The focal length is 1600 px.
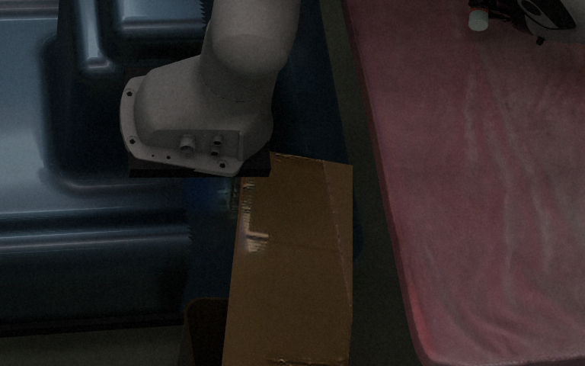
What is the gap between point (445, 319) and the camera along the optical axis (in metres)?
2.27

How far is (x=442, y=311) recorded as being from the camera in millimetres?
2271

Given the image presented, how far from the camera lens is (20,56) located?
2772mm

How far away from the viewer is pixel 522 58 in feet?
8.23

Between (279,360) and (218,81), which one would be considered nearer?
(218,81)

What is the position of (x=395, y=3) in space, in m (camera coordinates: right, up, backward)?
(0.162, 0.282, -2.520)

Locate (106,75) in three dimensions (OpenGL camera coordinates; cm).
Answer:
(-28.3, 16.3, -243.2)

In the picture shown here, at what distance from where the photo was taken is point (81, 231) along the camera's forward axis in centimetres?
260.8

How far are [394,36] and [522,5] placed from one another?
37.4 cm

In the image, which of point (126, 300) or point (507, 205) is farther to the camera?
point (126, 300)

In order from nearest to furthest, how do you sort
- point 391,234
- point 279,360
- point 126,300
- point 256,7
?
point 256,7, point 391,234, point 279,360, point 126,300

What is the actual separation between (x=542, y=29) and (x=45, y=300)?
97.9cm

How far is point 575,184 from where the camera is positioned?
7.918ft

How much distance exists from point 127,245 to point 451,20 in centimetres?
63.7

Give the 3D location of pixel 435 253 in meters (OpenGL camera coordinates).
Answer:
(0.206, -0.102, -2.314)

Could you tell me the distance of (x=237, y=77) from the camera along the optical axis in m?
2.14

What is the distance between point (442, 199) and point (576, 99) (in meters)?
0.30

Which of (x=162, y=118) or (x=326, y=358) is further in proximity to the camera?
(x=326, y=358)

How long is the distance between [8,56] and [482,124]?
857mm

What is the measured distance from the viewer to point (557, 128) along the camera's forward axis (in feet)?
8.06

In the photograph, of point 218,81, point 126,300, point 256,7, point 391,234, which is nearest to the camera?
point 256,7

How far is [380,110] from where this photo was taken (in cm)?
241.7

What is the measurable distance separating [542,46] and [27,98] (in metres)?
0.88
